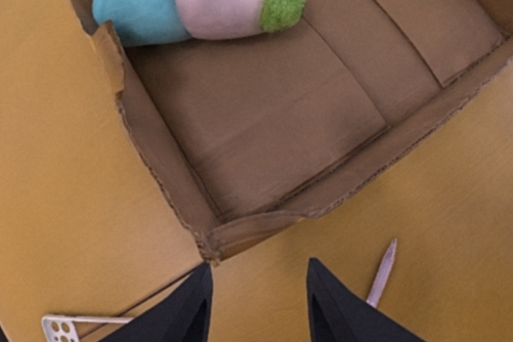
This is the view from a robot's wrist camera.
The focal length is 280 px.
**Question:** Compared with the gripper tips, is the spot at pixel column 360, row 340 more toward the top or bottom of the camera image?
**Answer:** bottom

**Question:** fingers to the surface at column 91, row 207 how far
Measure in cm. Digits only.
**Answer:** 22

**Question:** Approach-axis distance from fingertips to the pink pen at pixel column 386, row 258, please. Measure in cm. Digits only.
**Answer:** 10

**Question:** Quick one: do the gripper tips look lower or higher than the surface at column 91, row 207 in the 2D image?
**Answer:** lower

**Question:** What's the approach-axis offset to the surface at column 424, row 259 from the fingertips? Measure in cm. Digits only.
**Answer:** 10

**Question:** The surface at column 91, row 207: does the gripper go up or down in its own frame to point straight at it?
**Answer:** down

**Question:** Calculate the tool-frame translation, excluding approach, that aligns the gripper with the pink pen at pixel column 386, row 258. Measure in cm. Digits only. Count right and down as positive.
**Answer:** [+12, +8]

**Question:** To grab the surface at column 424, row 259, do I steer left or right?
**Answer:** right

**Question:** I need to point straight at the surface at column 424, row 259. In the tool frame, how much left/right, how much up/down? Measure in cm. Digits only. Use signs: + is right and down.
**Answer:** [+17, +9]

